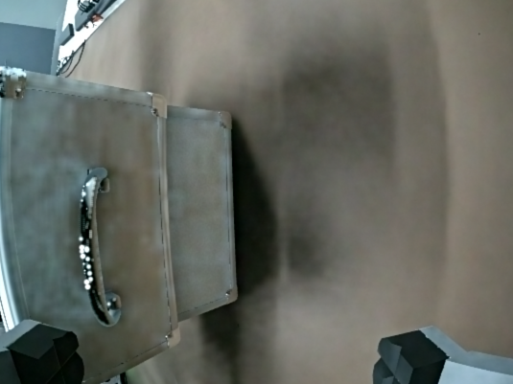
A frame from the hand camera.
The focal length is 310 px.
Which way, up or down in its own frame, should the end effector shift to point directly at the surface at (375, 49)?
The gripper should go up.
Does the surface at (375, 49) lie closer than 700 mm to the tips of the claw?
Yes.
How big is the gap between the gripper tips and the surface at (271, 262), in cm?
29.3 cm, roughly.
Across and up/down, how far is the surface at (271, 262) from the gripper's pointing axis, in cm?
Move the gripper 3.8 cm to the right and 6.6 cm down.
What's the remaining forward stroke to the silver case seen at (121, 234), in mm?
Roughly 162 mm.
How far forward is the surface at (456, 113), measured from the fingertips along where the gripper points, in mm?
Approx. 141 mm.
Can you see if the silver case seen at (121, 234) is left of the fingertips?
Yes.
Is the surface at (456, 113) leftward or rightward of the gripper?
Looks like right.
